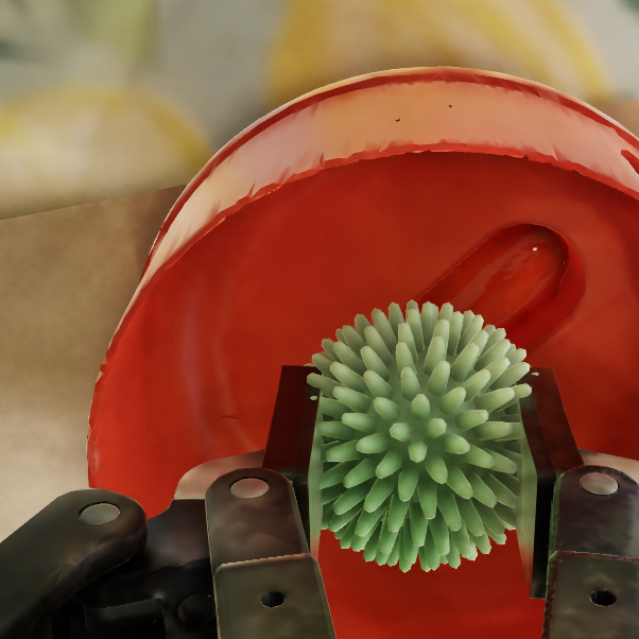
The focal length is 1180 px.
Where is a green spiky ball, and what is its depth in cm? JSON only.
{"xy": [443, 476], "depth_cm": 17.4}
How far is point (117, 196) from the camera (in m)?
0.25
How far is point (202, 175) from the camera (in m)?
0.22
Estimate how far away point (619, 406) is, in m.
0.25
